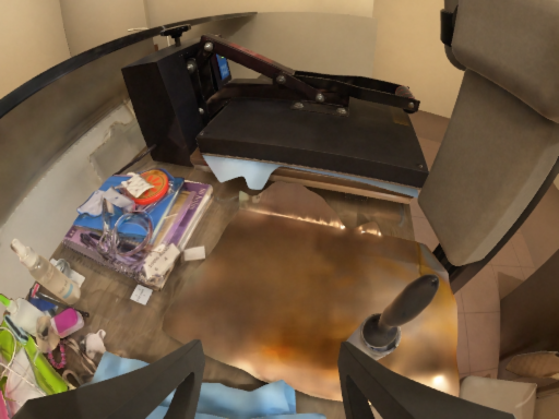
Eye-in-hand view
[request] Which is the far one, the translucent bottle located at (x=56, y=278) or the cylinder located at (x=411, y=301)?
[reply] translucent bottle
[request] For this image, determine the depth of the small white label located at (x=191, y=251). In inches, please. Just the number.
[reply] 14.4
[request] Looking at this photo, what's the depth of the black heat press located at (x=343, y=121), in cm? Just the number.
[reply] 40.2
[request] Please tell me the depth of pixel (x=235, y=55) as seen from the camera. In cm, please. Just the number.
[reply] 41.0
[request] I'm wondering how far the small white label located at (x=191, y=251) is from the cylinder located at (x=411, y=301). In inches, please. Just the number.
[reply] 12.9
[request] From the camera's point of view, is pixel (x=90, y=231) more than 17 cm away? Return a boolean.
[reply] True
